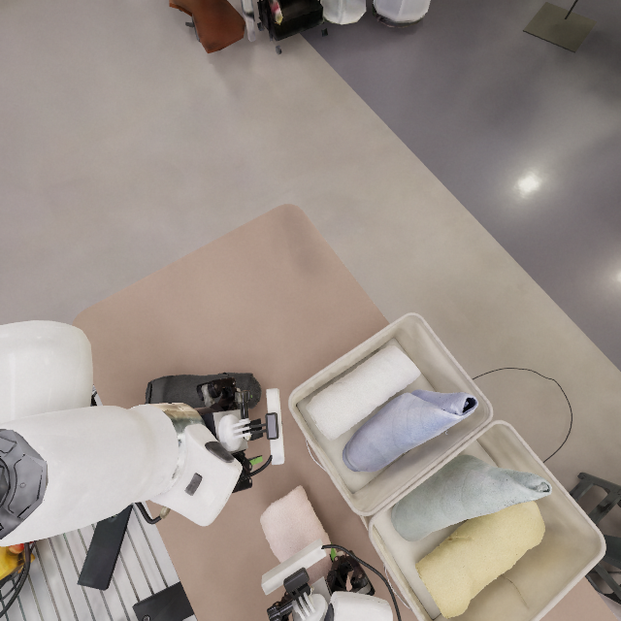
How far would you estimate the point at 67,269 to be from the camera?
5.944 feet

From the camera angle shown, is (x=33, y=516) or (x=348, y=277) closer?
(x=33, y=516)

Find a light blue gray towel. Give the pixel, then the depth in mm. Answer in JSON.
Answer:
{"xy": [474, 479], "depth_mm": 524}

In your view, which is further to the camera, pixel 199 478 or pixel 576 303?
pixel 576 303

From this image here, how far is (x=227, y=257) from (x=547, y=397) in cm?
157.2

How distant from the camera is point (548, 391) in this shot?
5.142 ft

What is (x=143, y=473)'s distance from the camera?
0.915ft

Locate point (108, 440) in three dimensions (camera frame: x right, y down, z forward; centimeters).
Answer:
(-15.3, 9.8, 25.9)

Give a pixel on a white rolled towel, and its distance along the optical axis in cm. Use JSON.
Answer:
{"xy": [358, 387], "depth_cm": 62.5}

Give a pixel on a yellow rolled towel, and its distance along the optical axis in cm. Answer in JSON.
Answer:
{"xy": [449, 575], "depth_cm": 52.7}

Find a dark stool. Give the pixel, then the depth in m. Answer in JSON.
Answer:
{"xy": [590, 482], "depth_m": 1.369}

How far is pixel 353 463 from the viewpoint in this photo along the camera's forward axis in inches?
24.57

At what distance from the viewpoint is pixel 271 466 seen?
66.5 cm

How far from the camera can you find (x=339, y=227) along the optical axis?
1873 millimetres

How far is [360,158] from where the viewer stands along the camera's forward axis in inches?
79.87

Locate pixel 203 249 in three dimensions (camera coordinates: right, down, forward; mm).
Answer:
(-260, -147, 827)

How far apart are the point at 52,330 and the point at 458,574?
0.643 metres

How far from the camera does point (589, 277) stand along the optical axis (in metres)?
1.752

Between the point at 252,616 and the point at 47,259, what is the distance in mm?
1981

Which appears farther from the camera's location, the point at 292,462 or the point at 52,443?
the point at 292,462

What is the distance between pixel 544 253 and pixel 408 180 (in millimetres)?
823
